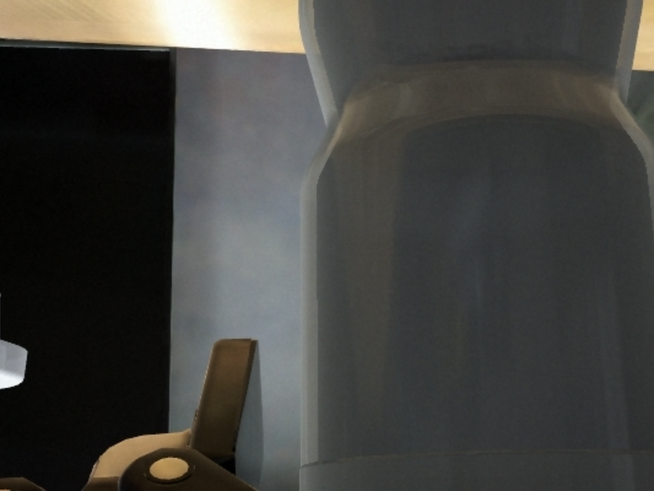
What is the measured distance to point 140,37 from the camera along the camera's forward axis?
0.453 m

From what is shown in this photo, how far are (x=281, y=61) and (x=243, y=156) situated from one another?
0.187 metres

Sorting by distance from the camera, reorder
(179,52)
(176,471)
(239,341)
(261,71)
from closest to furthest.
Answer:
(176,471) < (239,341) < (179,52) < (261,71)

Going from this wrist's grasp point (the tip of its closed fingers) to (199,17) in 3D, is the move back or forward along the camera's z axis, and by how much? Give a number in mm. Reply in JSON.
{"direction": "forward", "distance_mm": 267}

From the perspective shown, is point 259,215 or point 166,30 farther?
point 259,215

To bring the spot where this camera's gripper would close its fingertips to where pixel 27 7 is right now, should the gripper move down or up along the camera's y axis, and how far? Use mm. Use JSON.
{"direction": "up", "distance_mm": 127}

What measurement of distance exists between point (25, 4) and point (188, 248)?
0.824 meters

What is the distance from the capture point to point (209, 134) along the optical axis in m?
1.307

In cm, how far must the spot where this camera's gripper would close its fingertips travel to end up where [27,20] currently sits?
34.0

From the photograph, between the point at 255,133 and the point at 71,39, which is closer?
the point at 71,39

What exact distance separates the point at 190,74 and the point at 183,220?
215 mm

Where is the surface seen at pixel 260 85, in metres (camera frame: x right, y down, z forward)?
(-0.098, -0.237, 1.394)

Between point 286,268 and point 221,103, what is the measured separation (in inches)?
9.88

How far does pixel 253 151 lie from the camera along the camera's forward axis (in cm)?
135.4

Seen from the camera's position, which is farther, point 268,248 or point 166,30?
point 268,248

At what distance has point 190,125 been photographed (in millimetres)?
1289

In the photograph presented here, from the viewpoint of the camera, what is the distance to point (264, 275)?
1.314 metres

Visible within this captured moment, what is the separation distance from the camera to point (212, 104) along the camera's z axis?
1324 millimetres

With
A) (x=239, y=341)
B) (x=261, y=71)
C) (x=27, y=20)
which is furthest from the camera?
(x=261, y=71)

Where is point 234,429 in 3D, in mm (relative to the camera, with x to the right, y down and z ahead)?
(-12, 24, 124)

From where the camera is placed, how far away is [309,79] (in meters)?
1.468

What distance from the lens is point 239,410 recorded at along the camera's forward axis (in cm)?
12.9

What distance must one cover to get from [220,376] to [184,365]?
1075mm

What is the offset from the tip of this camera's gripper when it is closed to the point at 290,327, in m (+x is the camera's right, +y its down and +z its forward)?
(-0.083, 0.095, 1.155)

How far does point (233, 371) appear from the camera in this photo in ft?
0.461

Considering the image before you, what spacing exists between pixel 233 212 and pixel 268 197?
0.232 ft

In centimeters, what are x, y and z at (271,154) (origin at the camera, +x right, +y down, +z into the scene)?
(-8.1, -13.4, 137.7)
